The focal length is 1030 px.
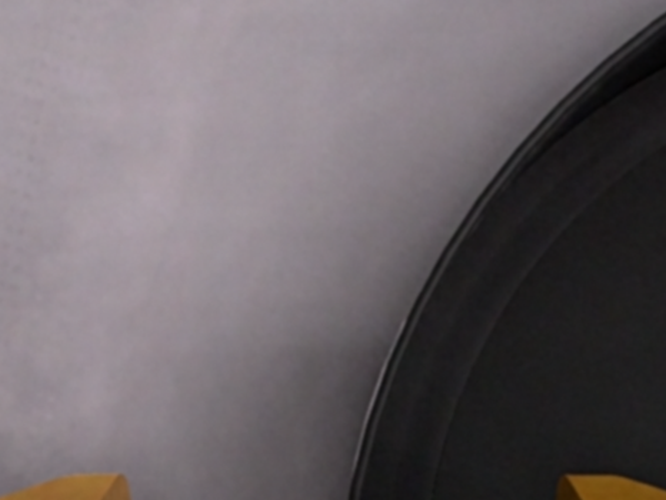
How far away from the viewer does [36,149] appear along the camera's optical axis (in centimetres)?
13.7

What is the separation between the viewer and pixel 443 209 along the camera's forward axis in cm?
13.4

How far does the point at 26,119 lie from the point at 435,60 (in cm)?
5.5

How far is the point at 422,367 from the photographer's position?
0.13 meters

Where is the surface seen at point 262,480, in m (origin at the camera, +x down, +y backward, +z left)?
(0.029, -0.130, 0.009)

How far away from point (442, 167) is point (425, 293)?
38mm

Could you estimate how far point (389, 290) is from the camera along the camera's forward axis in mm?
133

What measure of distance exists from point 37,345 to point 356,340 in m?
0.04

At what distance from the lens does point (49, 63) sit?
0.14m

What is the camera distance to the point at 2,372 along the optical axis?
13.3 centimetres

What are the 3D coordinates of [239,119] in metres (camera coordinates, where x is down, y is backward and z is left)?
(-0.017, -0.137, 0.012)

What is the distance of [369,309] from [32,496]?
5.6 centimetres

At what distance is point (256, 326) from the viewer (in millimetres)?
133

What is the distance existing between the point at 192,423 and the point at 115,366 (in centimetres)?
1.3

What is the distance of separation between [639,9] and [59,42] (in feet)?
0.25

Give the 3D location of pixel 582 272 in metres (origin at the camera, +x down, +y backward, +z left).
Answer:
(0.003, -0.129, -0.031)

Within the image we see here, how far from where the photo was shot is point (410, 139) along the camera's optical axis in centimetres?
13.5

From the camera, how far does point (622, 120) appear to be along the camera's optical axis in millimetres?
132
